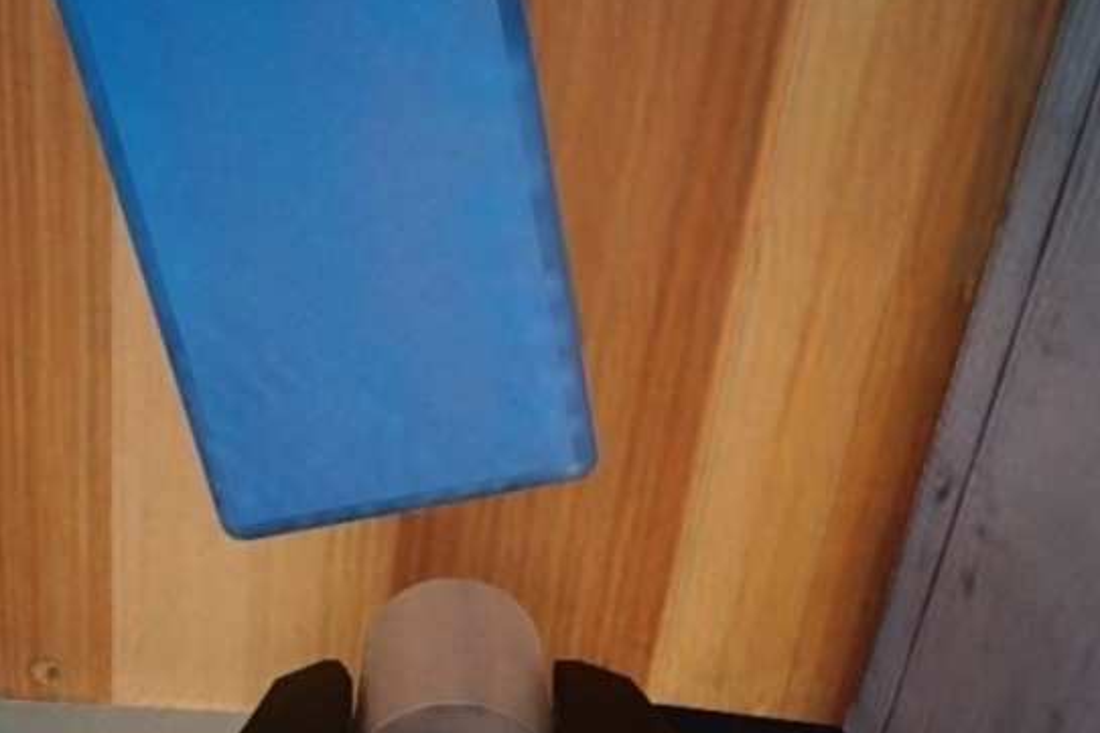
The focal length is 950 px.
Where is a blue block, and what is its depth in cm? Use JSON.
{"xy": [344, 143], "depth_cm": 6.1}
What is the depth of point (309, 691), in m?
0.13
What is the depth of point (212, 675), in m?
0.21
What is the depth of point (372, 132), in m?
0.06
